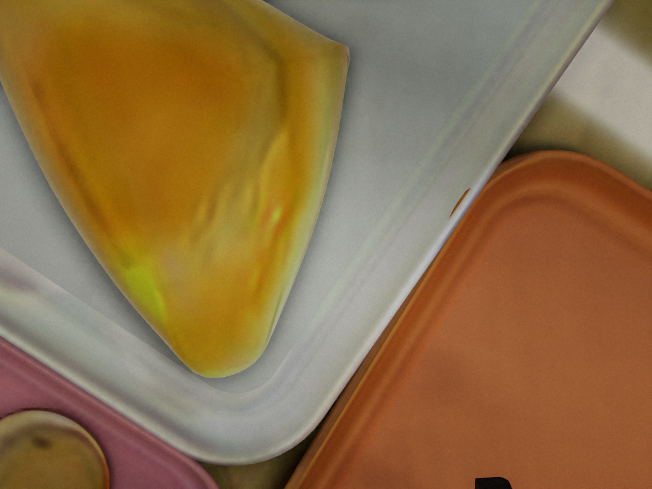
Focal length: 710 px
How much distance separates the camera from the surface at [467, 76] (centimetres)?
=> Estimated at 22 cm.
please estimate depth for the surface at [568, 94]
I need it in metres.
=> The surface at [568, 94] sits about 0.22 m away.
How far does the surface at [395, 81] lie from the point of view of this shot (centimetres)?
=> About 22 cm.
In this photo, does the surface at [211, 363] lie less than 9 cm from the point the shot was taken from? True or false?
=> False
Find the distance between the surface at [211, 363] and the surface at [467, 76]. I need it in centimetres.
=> Just about 12 cm.
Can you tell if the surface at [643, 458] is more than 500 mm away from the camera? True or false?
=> False
